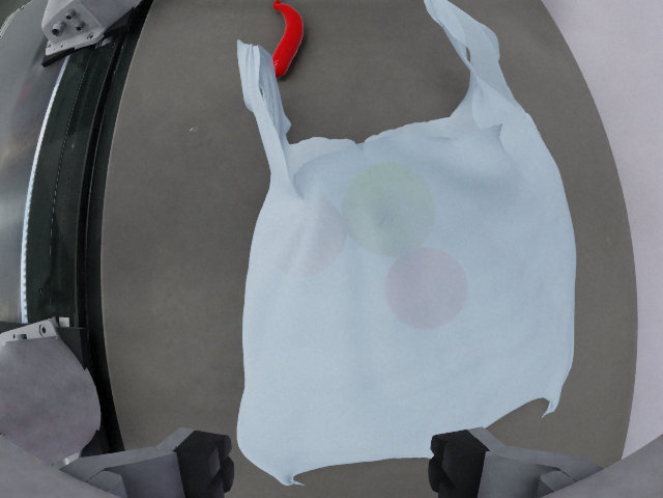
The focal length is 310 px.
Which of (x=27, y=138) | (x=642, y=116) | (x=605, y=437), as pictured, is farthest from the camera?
(x=27, y=138)

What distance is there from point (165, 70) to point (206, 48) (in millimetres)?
62

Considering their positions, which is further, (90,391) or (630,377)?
(630,377)

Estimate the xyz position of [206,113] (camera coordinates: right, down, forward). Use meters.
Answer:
(-0.143, -0.155, 0.318)

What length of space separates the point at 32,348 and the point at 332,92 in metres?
0.439

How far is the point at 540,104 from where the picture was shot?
0.333 meters

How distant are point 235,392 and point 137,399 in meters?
0.123

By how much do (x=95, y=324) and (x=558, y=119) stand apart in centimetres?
65.8

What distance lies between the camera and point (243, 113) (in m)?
0.318

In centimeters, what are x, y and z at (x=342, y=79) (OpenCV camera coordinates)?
(1.3, -19.6, 32.7)

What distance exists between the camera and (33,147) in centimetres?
30.8

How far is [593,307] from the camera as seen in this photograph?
29.8cm

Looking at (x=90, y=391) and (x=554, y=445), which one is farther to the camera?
(x=554, y=445)

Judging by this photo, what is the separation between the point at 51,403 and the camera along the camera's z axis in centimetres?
19.6

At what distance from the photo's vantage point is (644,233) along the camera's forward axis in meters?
0.284

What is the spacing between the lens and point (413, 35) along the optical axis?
13.39 inches

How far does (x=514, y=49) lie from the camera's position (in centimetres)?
34.5
